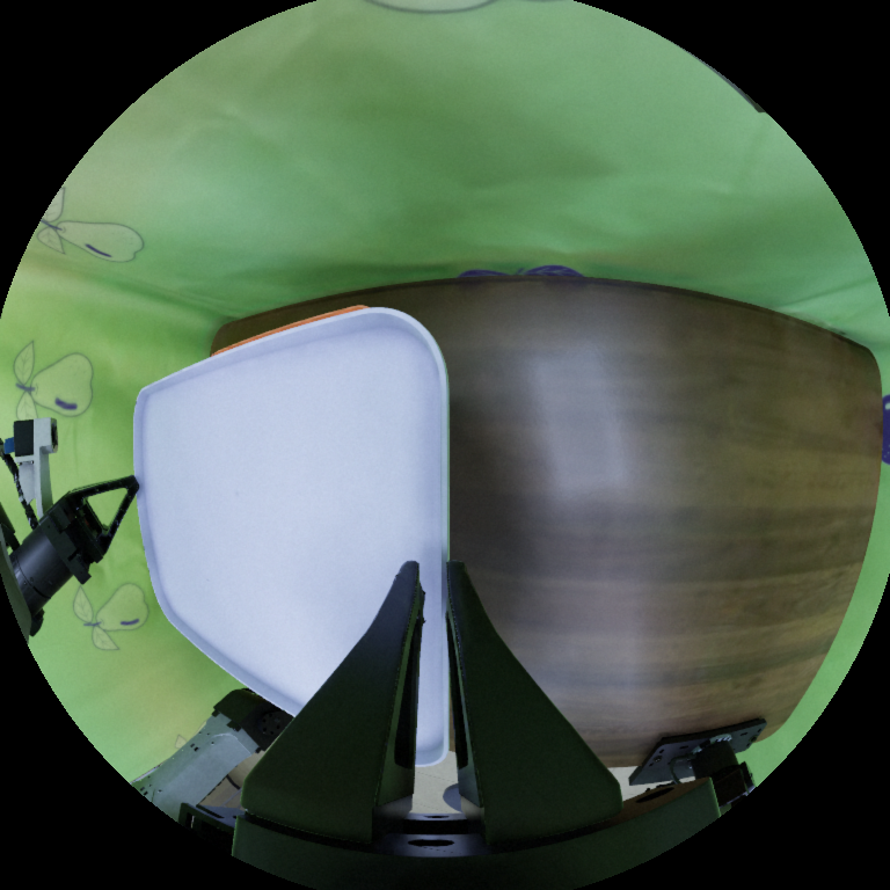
Give the lateral move that would center the gripper on the point at [761, 432]. (Unit: millimetres) Answer in JSON. Positive means right. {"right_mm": 315}
Is the point at [192, 471] inside 400 millimetres of the manipulator's finger tips? Answer in JSON. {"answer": true}
So how far away from us is the point at [761, 432] in this picture, in millimetres? Answer in JSON. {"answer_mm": 201}
In the direction the gripper is pointing, how far off is the point at [692, 465], in millimetres? Answer in JSON. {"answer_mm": 123}
How far laterally do the gripper fingers have to travel to be aligned with the point at [692, 465], in millimetres? Answer in JSON. Count right as positive. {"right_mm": 230}
